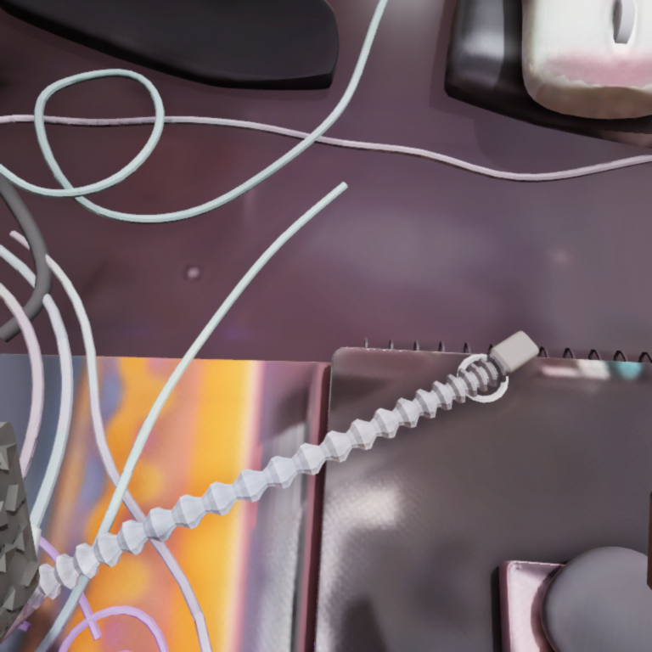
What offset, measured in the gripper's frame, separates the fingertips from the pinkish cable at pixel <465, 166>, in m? 0.057 m right, 0.037 m up, 0.185 m forward
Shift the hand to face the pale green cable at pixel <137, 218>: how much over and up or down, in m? 0.078 m left, 0.017 m up
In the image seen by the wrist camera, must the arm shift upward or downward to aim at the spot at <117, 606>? Down
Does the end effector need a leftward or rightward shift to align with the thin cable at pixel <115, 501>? Left
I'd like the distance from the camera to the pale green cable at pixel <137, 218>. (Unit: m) 0.228 m
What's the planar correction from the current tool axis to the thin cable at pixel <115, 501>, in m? 0.068 m left, 0.061 m down
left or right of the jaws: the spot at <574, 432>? Right
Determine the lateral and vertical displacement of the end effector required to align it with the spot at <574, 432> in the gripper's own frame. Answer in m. 0.079 m right, 0.044 m down
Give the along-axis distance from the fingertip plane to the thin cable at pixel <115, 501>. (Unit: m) 0.088 m
